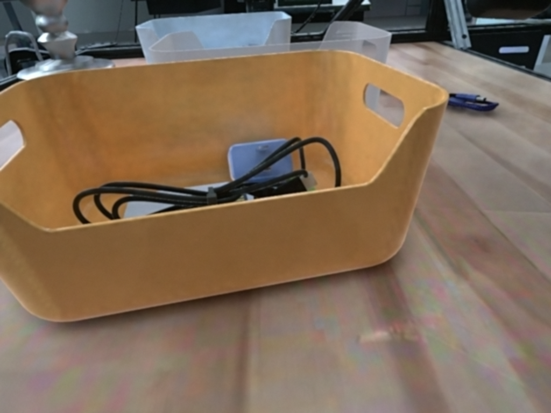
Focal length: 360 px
### Compare the depth of the spot at <411, 29> and the blue bundled cord at pixel <454, 99>; which is closer to the camera? Reply in plain English.
For the spot at <411, 29> versus the blue bundled cord at pixel <454, 99>, closer to the camera is the blue bundled cord at pixel <454, 99>.

### Compare the depth of the spot at <485, 411> and the spot at <529, 289>; which is closer to the camera? Reply in plain English.
For the spot at <485, 411> versus the spot at <529, 289>, closer to the camera is the spot at <485, 411>.

### Compare the depth of the black bundled cord at pixel <190, 203> and the spot at <128, 227>; which is closer to the camera? Reply in plain English.
For the black bundled cord at pixel <190, 203> versus the spot at <128, 227>, closer to the camera is the spot at <128, 227>.

### Compare the depth of the spot at <116, 383> and the spot at <496, 151>; which is closer to the camera? Reply in plain English.
For the spot at <116, 383> versus the spot at <496, 151>, closer to the camera is the spot at <116, 383>.

### I'd like the distance from the camera to the spot at <47, 105>. Use cm. Reply in plain English.
In camera coordinates, the spot at <47, 105> has a depth of 21.1 centimetres.

### Based on this photo, what's the distance between the blue bundled cord at pixel <454, 99> and the spot at <411, 29>? Use cm. Reply in plain English.
The distance from the blue bundled cord at pixel <454, 99> to the spot at <411, 29> is 50.0 centimetres.

